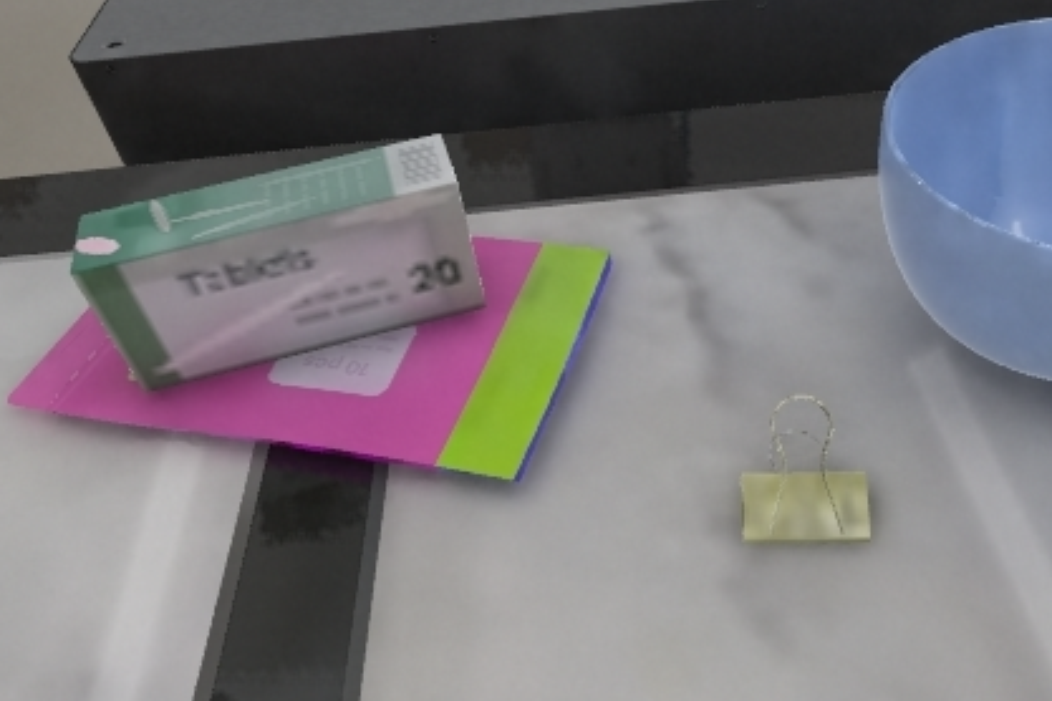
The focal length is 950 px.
End to end, the green white tablet box spans about 13.1cm.
The real width of the green white tablet box is roughly 6.5cm.
